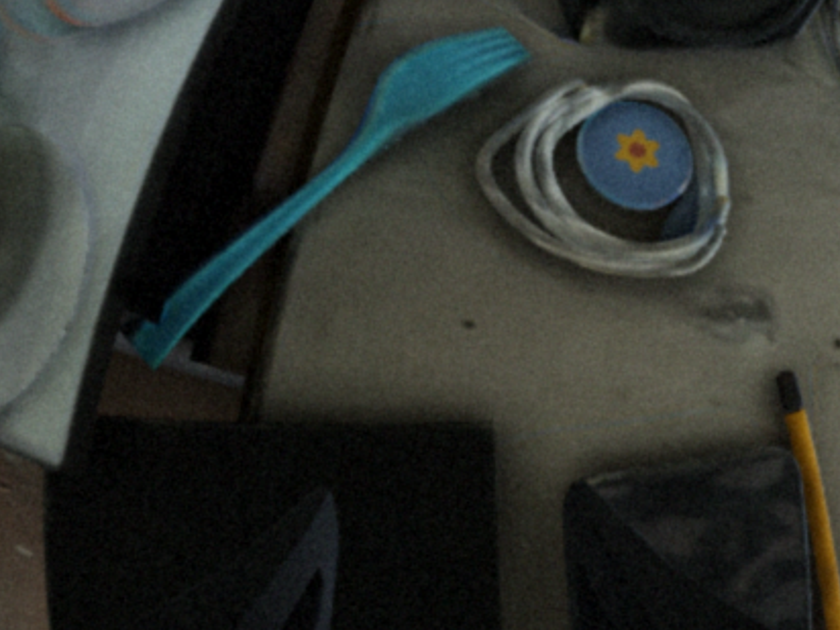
### What's the left/right, up/down, in/out move that gets the jaws onto the yellow pencil @ (828, 594)?
12.7 centimeters right, 8.4 centimeters down, 2.8 centimeters forward

### Guess how far the spot at (133, 5) is from the lens.
~16.3 centimeters

### Project the fingertip-to-blue plastic fork @ (435, 92) vector onto the approach axis: how long is it?
~13.5 centimeters

### Should the hand be moved left or right to match up with the spot at (133, 5)?
Left

### you need to point at the blue plastic fork @ (435, 92) - up or down in your camera picture?
Up

### In the tool frame, what's the up-or-down component of the offset to the spot at (133, 5) from the tool axis?
9.5 centimeters up

